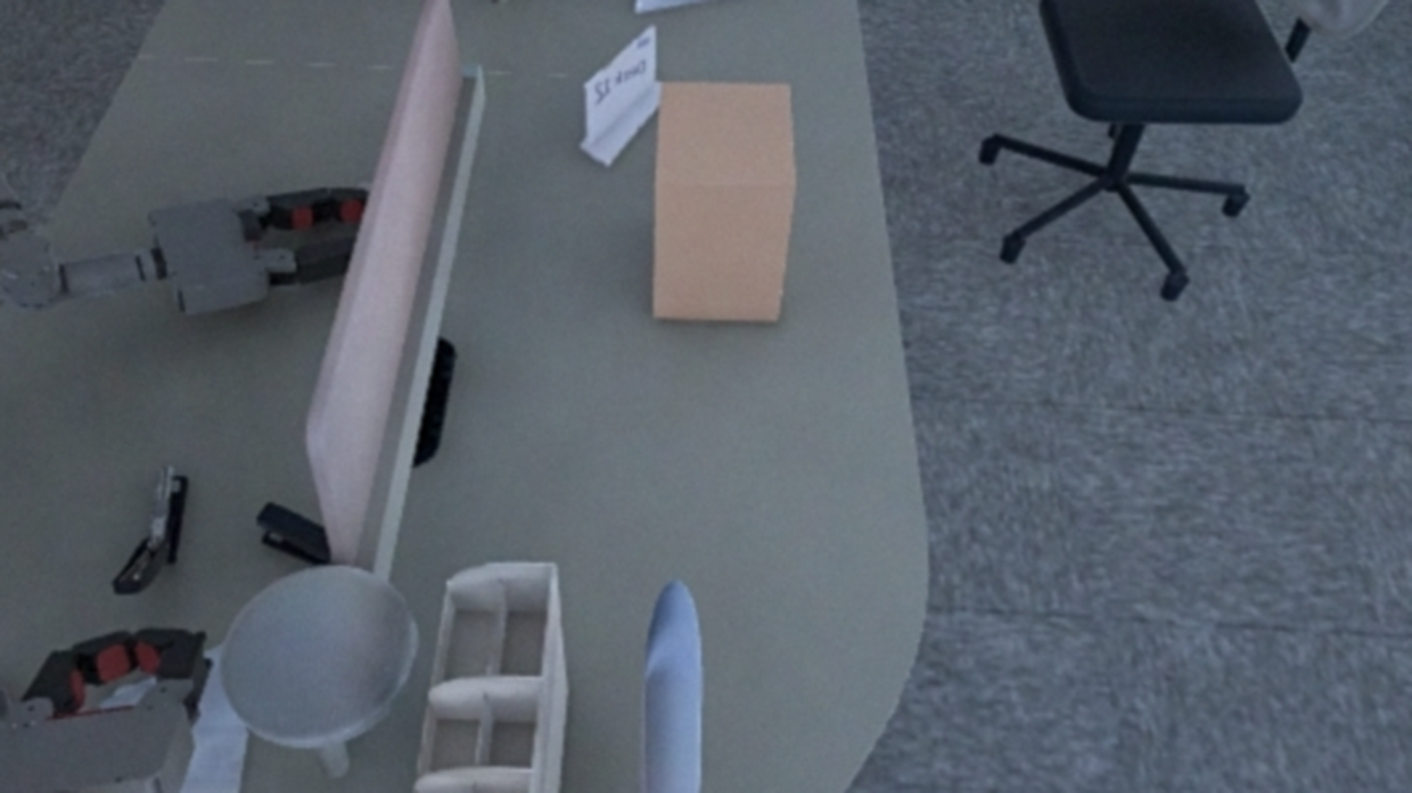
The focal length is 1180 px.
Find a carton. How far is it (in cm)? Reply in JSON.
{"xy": [715, 268], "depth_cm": 150.0}
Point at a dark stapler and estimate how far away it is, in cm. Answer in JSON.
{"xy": [149, 551], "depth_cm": 133.7}
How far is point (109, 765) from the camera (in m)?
0.998
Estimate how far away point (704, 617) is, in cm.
129.3
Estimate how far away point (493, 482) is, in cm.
141.5
